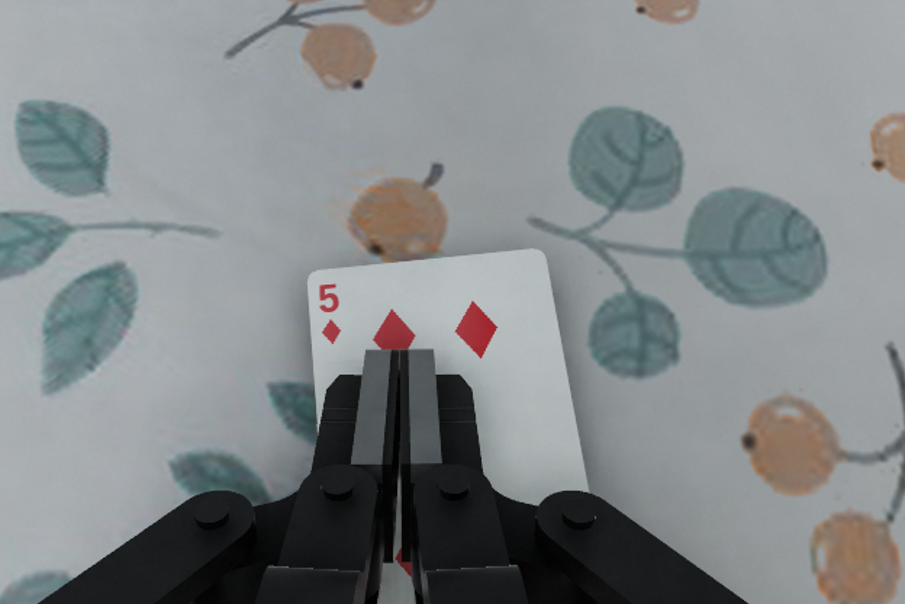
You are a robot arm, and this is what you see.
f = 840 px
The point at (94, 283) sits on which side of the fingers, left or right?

left

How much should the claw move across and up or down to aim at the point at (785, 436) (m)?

0.09 m right, 0.02 m down

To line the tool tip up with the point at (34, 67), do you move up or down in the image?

up

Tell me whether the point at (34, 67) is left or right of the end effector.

left

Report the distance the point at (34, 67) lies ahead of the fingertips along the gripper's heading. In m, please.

0.10 m

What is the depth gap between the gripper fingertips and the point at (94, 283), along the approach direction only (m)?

0.05 m

